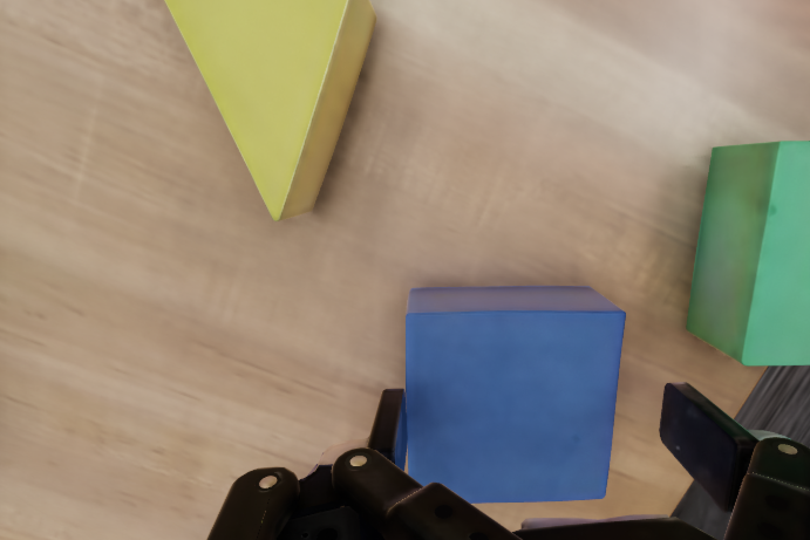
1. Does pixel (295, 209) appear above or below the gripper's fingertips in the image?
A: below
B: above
B
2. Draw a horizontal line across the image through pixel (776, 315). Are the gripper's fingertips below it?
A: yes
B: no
A
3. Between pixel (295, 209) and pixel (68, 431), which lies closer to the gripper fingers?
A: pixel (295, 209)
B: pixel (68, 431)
A
